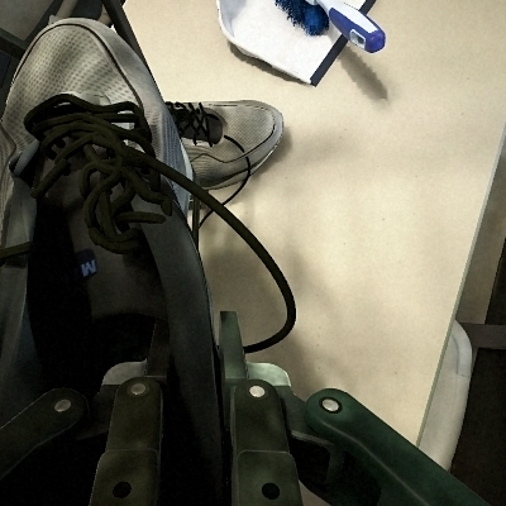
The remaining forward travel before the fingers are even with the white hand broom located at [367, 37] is 0.350 meters.
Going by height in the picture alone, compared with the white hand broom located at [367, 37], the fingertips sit lower.
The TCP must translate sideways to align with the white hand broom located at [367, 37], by 0.182 meters to the right.
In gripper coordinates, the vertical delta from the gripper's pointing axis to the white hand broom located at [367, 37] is 0.128 meters up.
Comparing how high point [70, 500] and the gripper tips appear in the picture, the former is lower.
